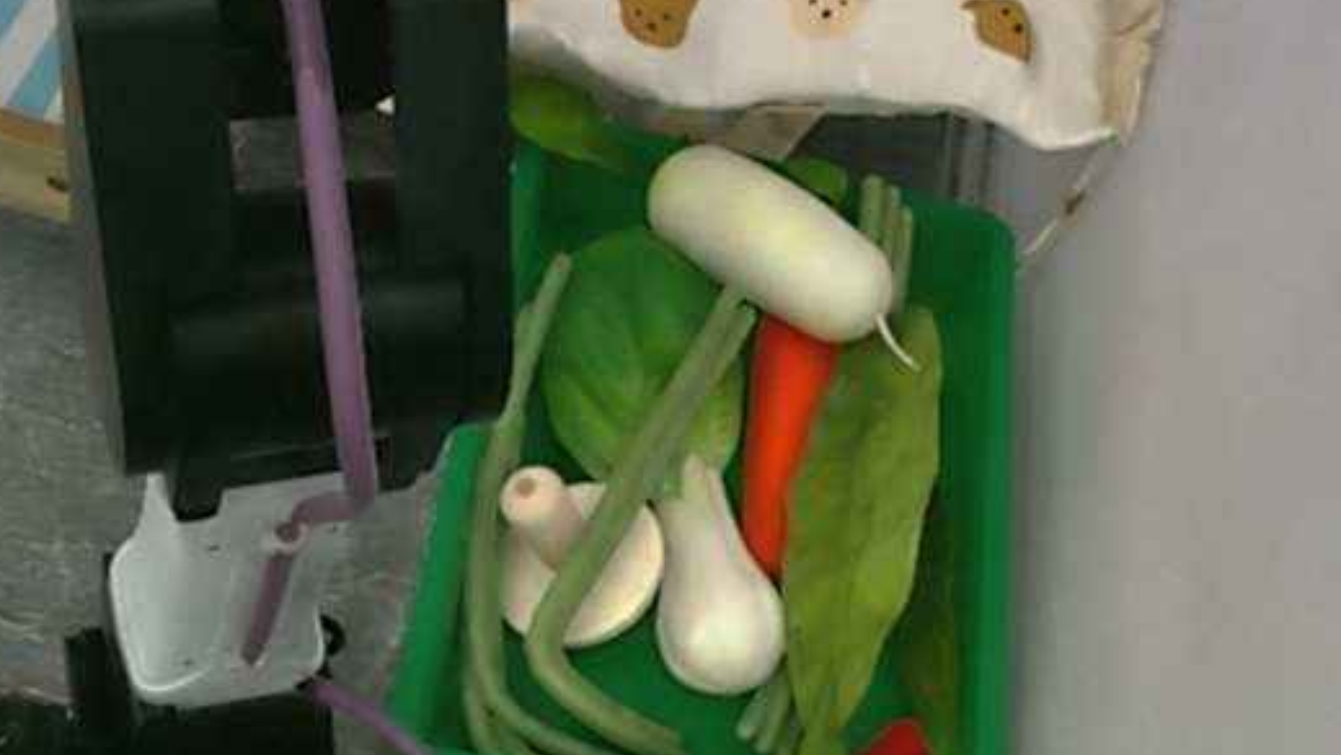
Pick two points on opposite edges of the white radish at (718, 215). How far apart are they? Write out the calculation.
True size ≈ 5.2 cm
Edges: (692, 258), (751, 161)
Size in the image = √((751 - 692)² + (258 - 161)²) = 114 px
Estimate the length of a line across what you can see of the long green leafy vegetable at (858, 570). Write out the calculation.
True size ≈ 7.4 cm
Edges: (783, 568), (953, 574)
Size in the image = √((953 - 783)² + (574 - 568)²) = 170 px
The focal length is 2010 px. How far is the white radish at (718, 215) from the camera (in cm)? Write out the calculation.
Depth = focal length · true size / size in the image = 2010 · 5.2 / 114 = 91.7 cm
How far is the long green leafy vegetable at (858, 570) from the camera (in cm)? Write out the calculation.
Depth = focal length · true size / size in the image = 2010 · 7.4 / 170 = 87.5 cm
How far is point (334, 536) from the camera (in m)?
0.552
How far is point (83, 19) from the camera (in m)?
0.396
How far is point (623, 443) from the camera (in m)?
0.884
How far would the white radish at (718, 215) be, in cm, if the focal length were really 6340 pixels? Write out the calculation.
Depth = focal length · true size / size in the image = 6340 · 5.2 / 114 = 289.2 cm
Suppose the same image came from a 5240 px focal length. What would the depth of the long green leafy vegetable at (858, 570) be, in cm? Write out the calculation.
Depth = focal length · true size / size in the image = 5240 · 7.4 / 170 = 228.1 cm
